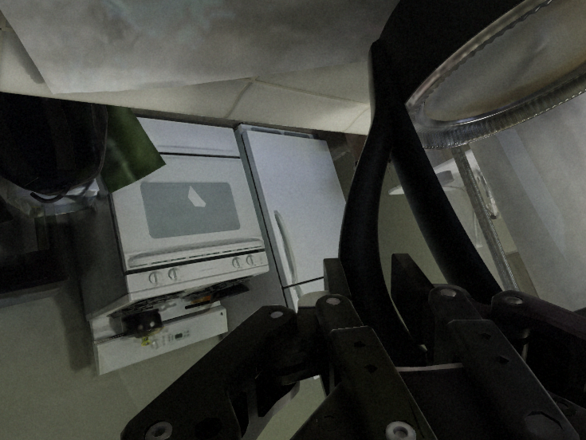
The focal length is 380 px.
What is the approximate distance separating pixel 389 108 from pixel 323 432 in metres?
0.141

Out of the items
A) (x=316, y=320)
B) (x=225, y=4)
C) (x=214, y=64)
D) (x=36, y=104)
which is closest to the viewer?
(x=316, y=320)

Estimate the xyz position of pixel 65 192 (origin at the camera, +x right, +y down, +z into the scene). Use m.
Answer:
(-0.734, -0.091, 1.264)

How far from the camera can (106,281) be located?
181.4 cm

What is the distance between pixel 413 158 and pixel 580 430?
0.377 ft

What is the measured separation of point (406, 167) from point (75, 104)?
135.7cm

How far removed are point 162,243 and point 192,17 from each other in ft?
5.449

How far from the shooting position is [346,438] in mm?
76

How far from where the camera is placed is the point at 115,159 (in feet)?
5.354

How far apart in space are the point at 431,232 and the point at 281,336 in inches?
3.55

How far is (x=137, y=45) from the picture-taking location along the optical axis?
0.216 meters

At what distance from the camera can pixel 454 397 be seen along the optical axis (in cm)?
8.5

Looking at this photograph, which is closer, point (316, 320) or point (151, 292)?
point (316, 320)

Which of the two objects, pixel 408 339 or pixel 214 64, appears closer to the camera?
pixel 408 339

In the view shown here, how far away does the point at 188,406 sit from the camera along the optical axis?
8.3cm

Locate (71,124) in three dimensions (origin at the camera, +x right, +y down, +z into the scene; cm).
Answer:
(-71.1, -30.8, 124.5)

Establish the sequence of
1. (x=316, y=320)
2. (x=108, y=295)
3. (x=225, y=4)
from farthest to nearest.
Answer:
(x=108, y=295)
(x=225, y=4)
(x=316, y=320)

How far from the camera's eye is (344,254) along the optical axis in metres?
0.164

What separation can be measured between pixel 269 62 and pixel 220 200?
6.004ft

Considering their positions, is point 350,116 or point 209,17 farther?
point 350,116

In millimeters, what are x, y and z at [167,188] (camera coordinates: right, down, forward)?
(-606, -154, 1867)

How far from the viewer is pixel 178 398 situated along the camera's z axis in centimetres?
8.6

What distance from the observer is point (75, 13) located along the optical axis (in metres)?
0.188
